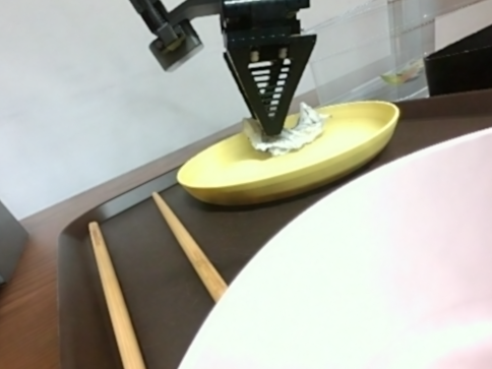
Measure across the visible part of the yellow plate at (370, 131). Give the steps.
True size ≈ 14.4 cm
Edge pixels: (186, 190), (396, 123)
Apparent size = √((396 - 186)² + (190 - 123)²) = 220 px
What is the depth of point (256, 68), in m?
0.227
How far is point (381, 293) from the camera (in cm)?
6.6
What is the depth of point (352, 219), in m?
0.061
